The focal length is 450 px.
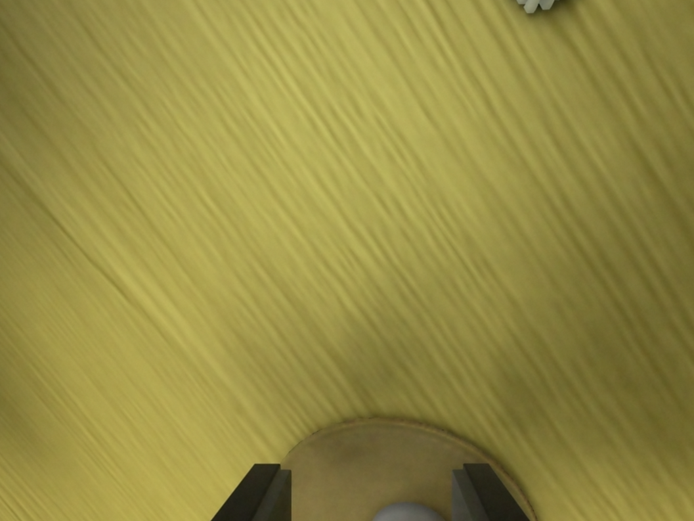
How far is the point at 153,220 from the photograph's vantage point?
153 mm

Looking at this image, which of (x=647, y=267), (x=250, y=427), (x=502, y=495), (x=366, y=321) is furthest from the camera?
(x=250, y=427)

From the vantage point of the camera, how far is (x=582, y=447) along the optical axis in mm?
132

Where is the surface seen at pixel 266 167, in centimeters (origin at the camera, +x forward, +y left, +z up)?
(13.8, 2.4, 2.8)

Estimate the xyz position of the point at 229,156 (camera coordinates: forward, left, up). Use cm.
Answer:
(14.1, 3.6, 3.2)

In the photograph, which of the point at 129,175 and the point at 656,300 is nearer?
the point at 656,300

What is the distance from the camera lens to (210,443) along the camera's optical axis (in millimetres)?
169

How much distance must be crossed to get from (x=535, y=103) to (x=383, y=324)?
76 millimetres

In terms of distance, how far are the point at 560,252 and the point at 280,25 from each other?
3.94 inches

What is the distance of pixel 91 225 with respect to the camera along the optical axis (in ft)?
0.525

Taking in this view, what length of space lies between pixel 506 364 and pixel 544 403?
1.7 cm

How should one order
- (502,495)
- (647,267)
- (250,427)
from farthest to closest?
(250,427)
(647,267)
(502,495)

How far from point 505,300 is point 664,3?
0.268 feet

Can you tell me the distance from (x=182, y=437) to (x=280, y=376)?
0.168 ft

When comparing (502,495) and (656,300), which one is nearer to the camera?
(502,495)

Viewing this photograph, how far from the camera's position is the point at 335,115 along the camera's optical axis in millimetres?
129

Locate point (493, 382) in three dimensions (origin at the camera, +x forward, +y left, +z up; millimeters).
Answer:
(135, -45, -38)

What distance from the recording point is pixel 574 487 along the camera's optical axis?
135 millimetres

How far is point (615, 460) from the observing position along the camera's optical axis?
13.0 centimetres

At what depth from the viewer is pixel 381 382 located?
145 mm

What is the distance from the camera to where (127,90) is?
14.5 cm

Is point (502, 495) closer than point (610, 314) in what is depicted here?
Yes

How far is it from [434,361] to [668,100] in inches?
3.68
